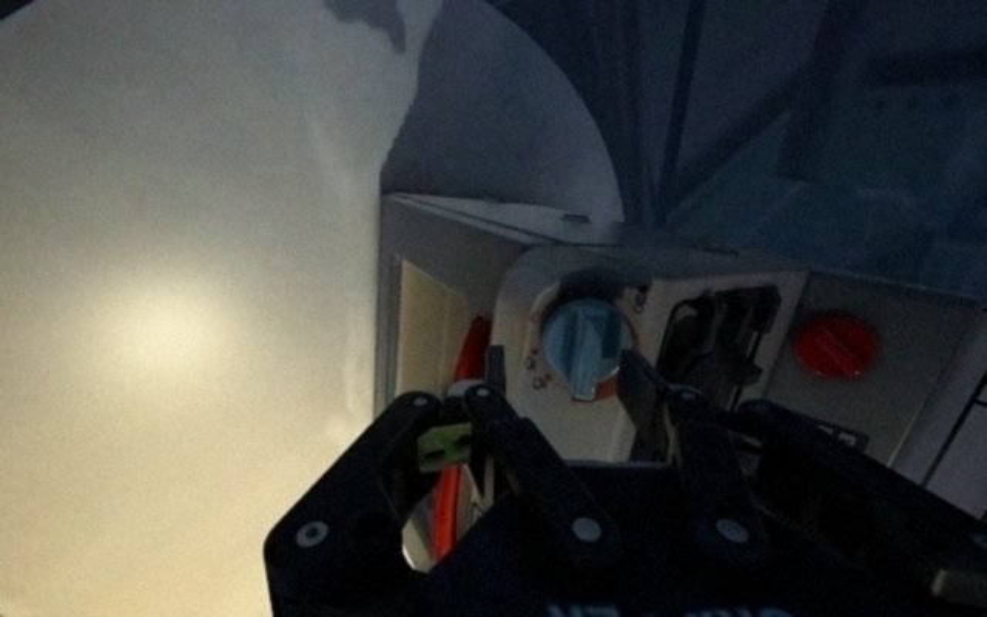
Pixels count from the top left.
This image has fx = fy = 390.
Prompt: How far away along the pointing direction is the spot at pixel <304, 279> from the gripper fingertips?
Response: Approx. 27.0 cm.

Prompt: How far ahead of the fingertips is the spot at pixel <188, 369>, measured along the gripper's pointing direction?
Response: The spot at pixel <188, 369> is 20.9 cm ahead.

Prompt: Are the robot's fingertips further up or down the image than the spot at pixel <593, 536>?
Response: In the image, the robot's fingertips appear further up.

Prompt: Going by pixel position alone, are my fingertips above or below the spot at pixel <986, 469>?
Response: In the shot, the fingertips are above the spot at pixel <986, 469>.

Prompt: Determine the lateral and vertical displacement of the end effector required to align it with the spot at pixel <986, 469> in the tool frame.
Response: It's 28.5 cm right and 9.9 cm down.

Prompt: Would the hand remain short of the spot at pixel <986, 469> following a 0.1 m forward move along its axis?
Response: nope

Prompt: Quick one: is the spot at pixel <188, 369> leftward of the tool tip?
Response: yep

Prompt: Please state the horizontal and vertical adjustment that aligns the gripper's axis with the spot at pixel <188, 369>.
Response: It's 33.8 cm left and 10.6 cm down in the gripper's frame.

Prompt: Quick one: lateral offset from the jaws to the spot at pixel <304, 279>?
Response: That's 23.7 cm left.

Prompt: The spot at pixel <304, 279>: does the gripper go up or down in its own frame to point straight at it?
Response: To aim directly at the spot at pixel <304, 279>, the end effector must shift, in its own frame, down.

